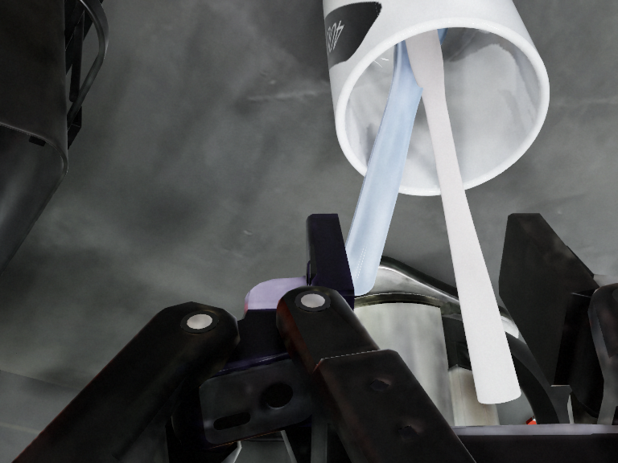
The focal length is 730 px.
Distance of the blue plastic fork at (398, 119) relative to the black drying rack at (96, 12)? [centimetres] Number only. 14.1
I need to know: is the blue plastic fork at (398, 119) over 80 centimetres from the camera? no
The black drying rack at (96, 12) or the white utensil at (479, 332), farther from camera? white utensil
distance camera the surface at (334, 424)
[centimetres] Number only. 9.3
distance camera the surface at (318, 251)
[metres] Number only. 0.143
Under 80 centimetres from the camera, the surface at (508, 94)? yes
